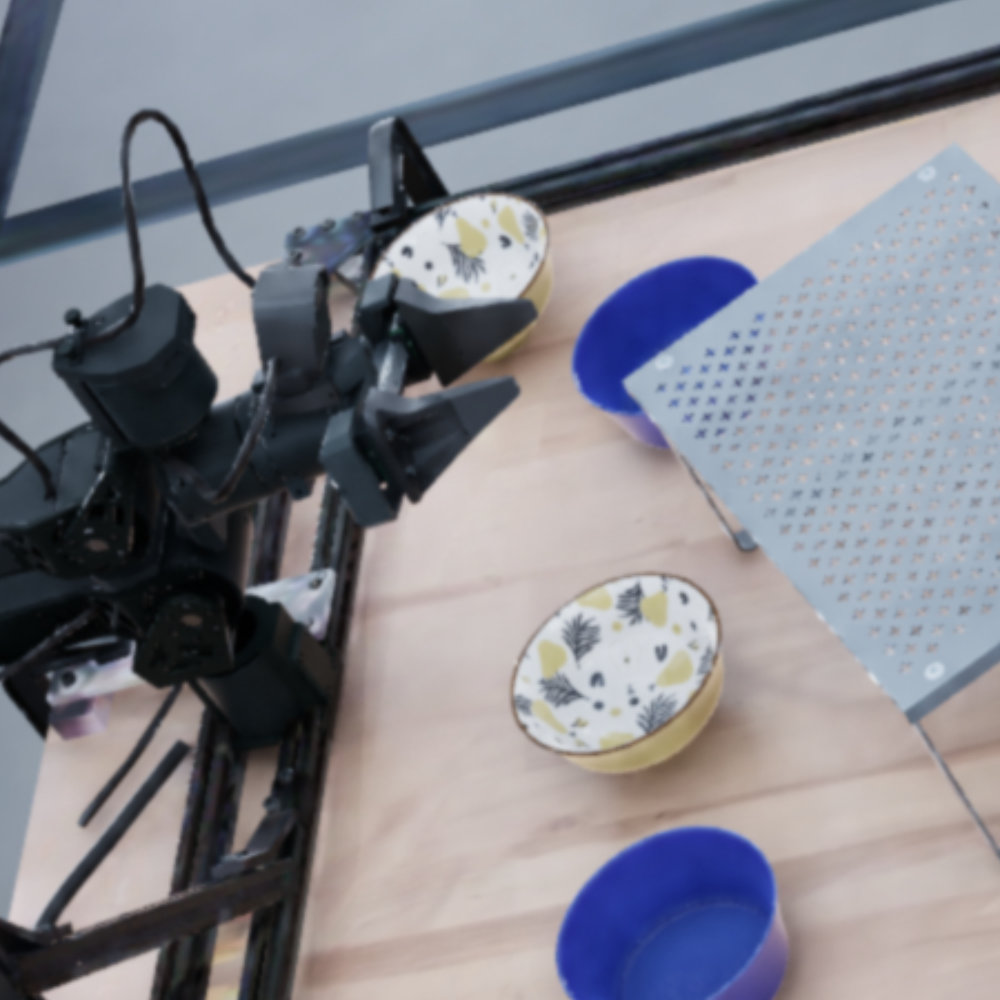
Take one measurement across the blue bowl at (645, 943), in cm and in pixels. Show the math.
Actual size ≈ 11.6 cm
Edges: (588, 878), (777, 993)
Size in the image = √((777 − 588)² + (993 − 878)²) = 221 px
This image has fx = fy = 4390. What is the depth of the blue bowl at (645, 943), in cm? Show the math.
Depth = focal length × actual size / size in the image = 4390 × 11.6 / 221 = 230.4 cm
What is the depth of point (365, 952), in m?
2.302
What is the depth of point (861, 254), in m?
2.292
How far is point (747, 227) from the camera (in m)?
2.564
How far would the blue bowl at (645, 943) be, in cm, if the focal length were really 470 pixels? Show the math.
Depth = focal length × actual size / size in the image = 470 × 11.6 / 221 = 24.7 cm
